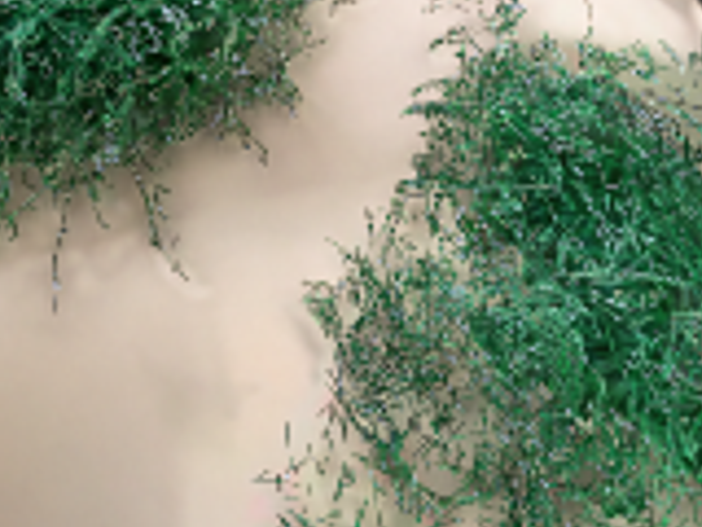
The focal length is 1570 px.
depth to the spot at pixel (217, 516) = 0.997 m
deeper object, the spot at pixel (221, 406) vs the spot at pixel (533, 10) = the spot at pixel (533, 10)
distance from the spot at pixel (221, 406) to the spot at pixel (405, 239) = 0.185 m
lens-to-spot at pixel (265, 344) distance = 1.064 m
